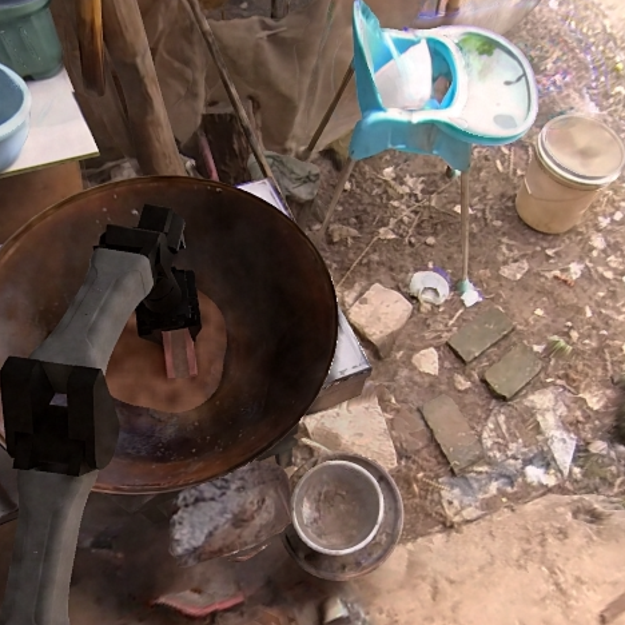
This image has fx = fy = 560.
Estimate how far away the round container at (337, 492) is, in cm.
114.4
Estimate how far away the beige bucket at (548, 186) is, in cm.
203.4
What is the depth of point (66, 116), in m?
1.067
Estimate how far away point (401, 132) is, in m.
1.488
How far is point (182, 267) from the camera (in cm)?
98.3
